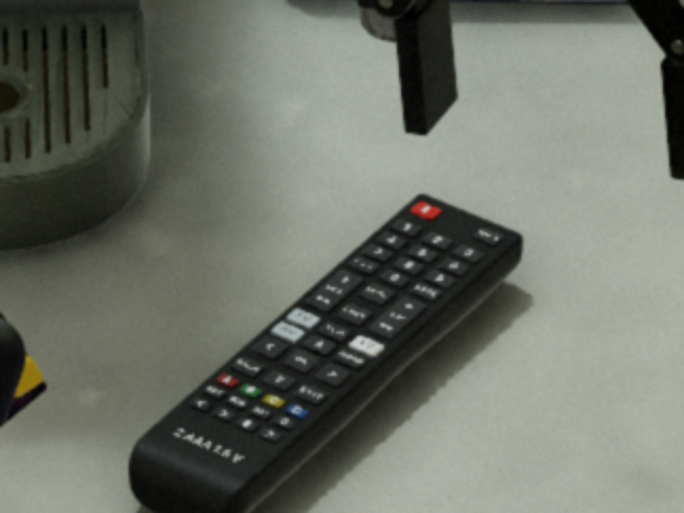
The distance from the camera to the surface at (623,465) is one hundred ninety-eight centimetres.
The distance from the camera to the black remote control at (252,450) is one hundred ninety-four centimetres.
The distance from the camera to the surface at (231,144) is two hundred eleven centimetres.
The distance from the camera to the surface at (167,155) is two hundred eleven centimetres.
